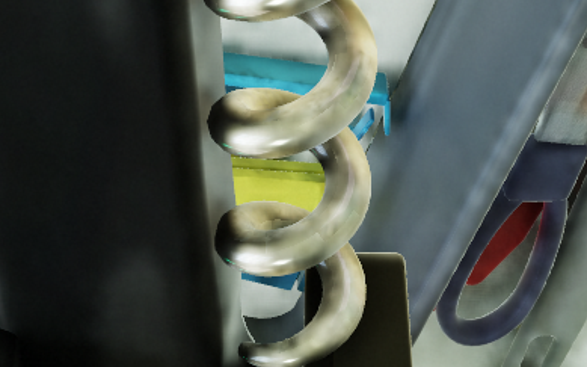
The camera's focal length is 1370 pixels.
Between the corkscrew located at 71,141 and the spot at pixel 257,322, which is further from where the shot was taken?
The spot at pixel 257,322
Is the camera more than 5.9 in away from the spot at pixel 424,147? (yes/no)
Yes
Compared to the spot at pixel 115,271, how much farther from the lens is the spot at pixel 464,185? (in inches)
About 10.0 in
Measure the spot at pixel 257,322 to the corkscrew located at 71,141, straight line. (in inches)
About 14.1 in
